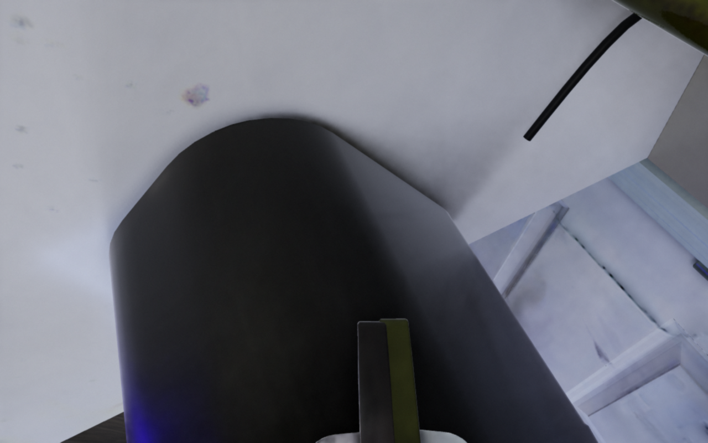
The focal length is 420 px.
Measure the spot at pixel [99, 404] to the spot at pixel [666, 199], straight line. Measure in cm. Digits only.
56.7

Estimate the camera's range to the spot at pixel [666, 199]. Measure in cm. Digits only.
42.7

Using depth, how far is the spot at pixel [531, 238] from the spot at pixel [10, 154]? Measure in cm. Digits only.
67.2

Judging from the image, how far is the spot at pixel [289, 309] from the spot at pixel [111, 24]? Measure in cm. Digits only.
12.0

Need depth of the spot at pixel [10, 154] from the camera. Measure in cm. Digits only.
17.1

